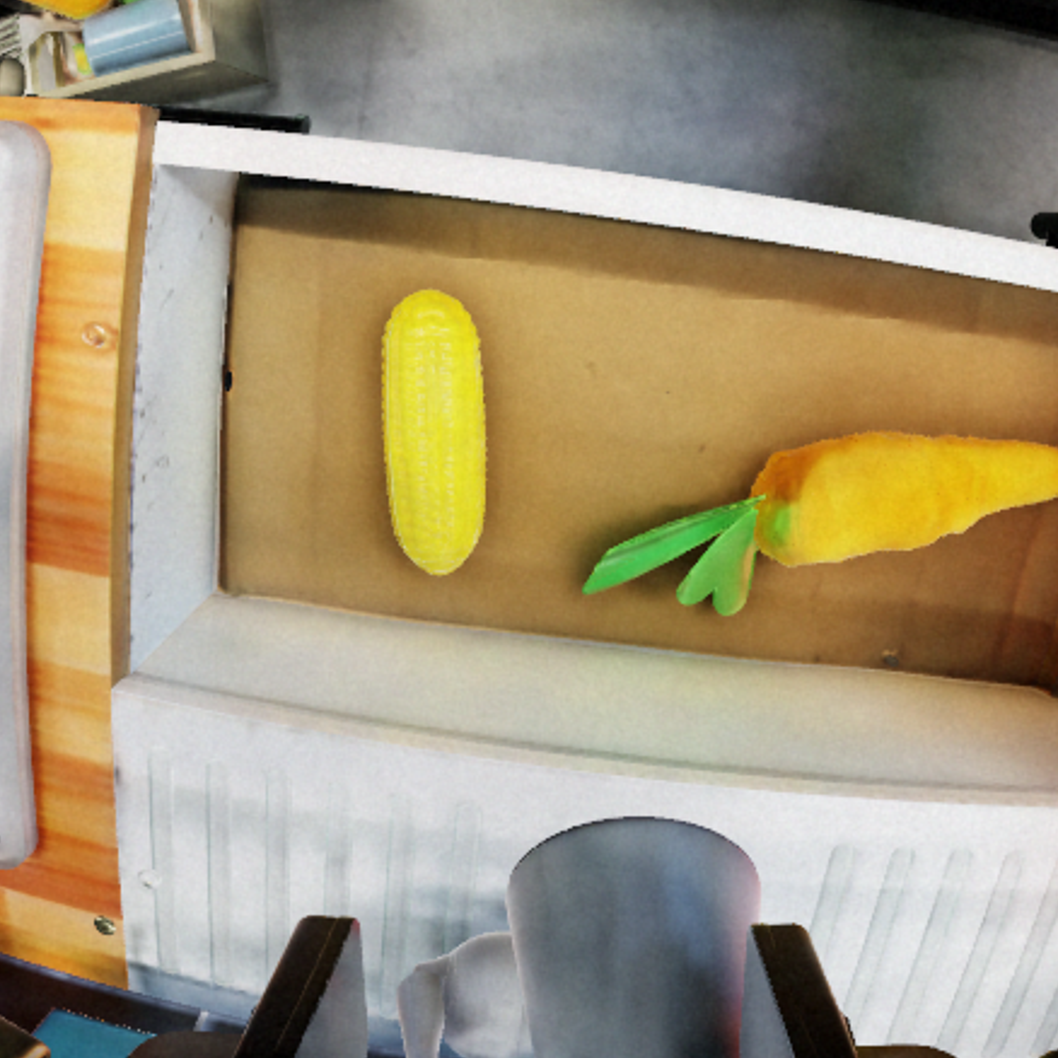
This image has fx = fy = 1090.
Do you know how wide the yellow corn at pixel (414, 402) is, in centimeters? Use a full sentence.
To fit around the yellow corn at pixel (414, 402), the fingers should spread 3.2 centimeters.

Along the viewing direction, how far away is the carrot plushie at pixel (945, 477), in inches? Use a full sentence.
The distance between the lens and the carrot plushie at pixel (945, 477) is 13.1 inches.

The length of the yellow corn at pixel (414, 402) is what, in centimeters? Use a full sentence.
The estimated length of the yellow corn at pixel (414, 402) is 9.1 centimeters.

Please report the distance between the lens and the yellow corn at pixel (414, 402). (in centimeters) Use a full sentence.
The yellow corn at pixel (414, 402) lies at roughly 32.9 centimeters from the camera.

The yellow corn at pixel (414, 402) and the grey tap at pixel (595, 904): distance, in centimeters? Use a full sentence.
The yellow corn at pixel (414, 402) and the grey tap at pixel (595, 904) are 21.2 centimeters apart.

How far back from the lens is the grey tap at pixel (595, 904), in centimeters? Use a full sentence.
The z-distance from the camera to the grey tap at pixel (595, 904) is 13.5 centimeters.

